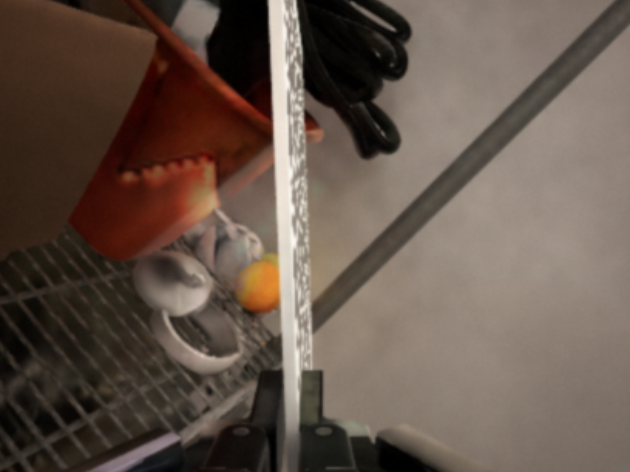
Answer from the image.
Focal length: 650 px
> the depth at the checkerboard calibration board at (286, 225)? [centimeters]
about 14.9 centimeters
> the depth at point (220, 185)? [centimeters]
about 54.6 centimeters
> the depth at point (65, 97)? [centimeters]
about 35.2 centimeters
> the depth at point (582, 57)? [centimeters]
about 56.6 centimeters
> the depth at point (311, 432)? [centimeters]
about 15.2 centimeters
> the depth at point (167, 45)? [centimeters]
about 49.6 centimeters
